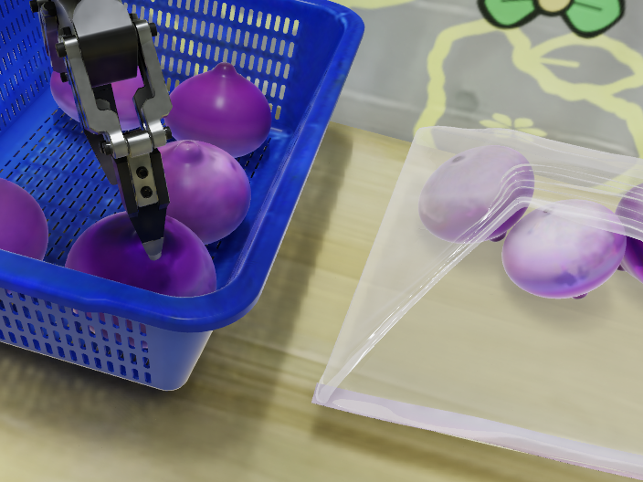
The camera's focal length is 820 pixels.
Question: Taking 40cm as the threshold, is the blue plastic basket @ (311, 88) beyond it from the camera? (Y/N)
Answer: Y.

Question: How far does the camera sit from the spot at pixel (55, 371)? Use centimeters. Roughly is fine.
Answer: 45

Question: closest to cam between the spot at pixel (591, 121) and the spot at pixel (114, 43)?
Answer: spot at pixel (114, 43)

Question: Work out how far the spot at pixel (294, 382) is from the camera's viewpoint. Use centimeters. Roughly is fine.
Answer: 48

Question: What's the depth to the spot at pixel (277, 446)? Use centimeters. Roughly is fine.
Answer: 44

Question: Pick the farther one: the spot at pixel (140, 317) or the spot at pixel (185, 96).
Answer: spot at pixel (185, 96)

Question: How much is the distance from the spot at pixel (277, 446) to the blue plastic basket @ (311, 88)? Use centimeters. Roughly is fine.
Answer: 29

